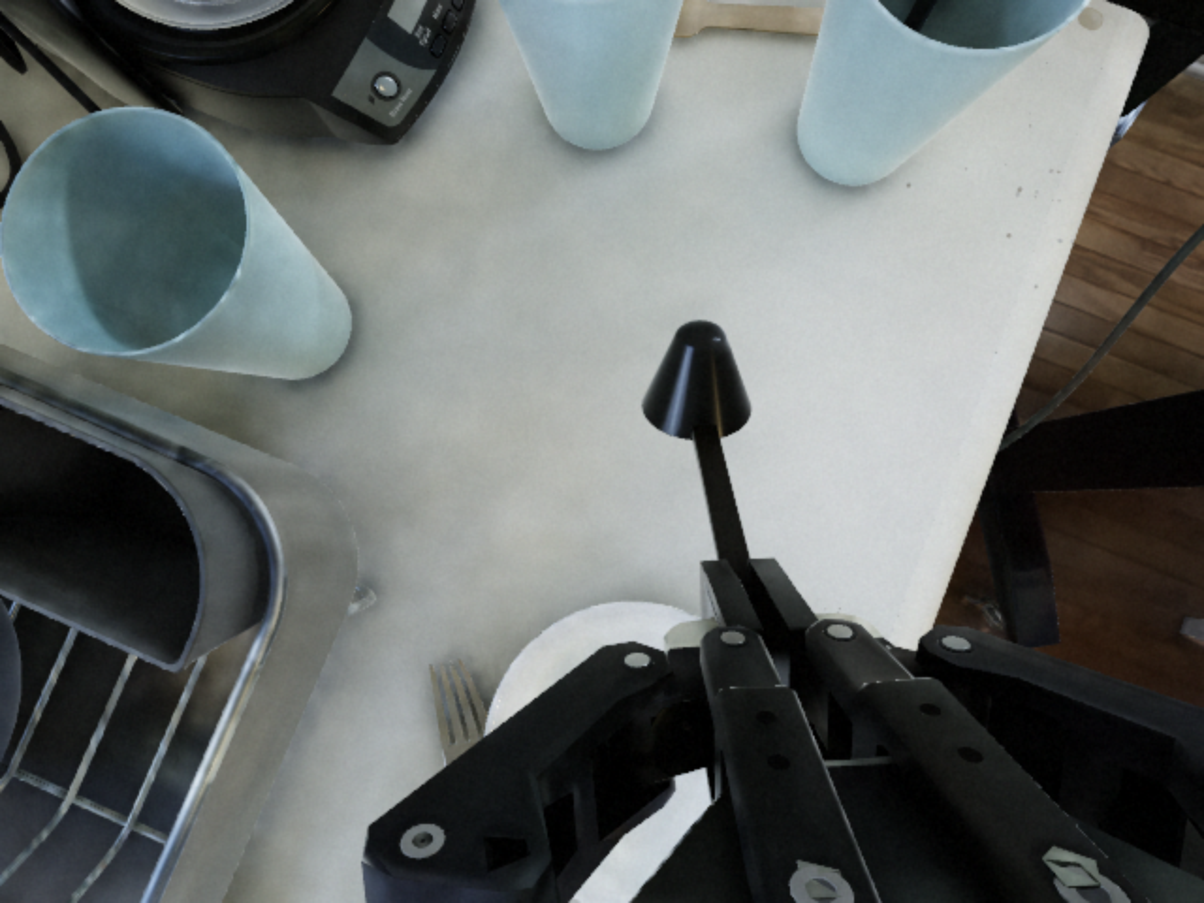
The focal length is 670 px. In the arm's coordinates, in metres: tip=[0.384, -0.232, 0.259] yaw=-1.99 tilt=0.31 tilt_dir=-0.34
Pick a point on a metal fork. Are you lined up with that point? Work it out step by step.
Metal fork: pixel (459, 738)
Going straight down, the gripper lands at: (678, 549)
Error right in the picture: about -0.115 m
Error up in the picture: about -0.088 m
Picture right, in the arm's axes = (cos(yaw), sin(yaw)) = (cos(-1.99), sin(-1.99)) = (-0.407, -0.913)
Picture up, in the arm's axes = (-sin(yaw), cos(yaw)) = (0.913, -0.407)
Move = error right * picture right + error up * picture up = -0.115 * (-0.407, -0.913) + (-0.088) * (0.913, -0.407) = (-0.034, 0.141) m
Target = tip + move = (0.384, -0.232) + (-0.034, 0.141) = (0.350, -0.091) m
Distance to move = sqrt((-0.034)^2 + 0.141^2) = 0.145 m
Lined up (within 0.02 m)? 0.145 >= 0.02, so no
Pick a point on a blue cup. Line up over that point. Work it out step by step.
Blue cup: pixel (113, 215)
Going straight down, the gripper lands at: (678, 549)
Error right in the picture: about -0.225 m
Error up in the picture: about 0.151 m
Picture right, in the arm's axes = (cos(yaw), sin(yaw)) = (cos(-1.99), sin(-1.99)) = (-0.407, -0.913)
Picture up, in the arm's axes = (-sin(yaw), cos(yaw)) = (0.913, -0.407)
Move = error right * picture right + error up * picture up = -0.225 * (-0.407, -0.913) + 0.151 * (0.913, -0.407) = (0.229, 0.144) m
Target = tip + move = (0.384, -0.232) + (0.229, 0.144) = (0.613, -0.088) m
Distance to move = sqrt(0.229^2 + 0.144^2) = 0.271 m
Lined up before the move (within 0.02 m)? 0.271 >= 0.02, so no
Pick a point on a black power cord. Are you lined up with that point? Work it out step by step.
Black power cord: pixel (14, 53)
Going straight down, the gripper lands at: (678, 549)
Error right in the picture: about -0.321 m
Error up in the picture: about 0.265 m
Picture right, in the arm's axes = (cos(yaw), sin(yaw)) = (cos(-1.99), sin(-1.99)) = (-0.407, -0.913)
Picture up, in the arm's axes = (-sin(yaw), cos(yaw)) = (0.913, -0.407)
Move = error right * picture right + error up * picture up = -0.321 * (-0.407, -0.913) + 0.265 * (0.913, -0.407) = (0.373, 0.185) m
Target = tip + move = (0.384, -0.232) + (0.373, 0.185) = (0.757, -0.047) m
Distance to move = sqrt(0.373^2 + 0.185^2) = 0.416 m
Lined up (within 0.02 m)? 0.416 >= 0.02, so no
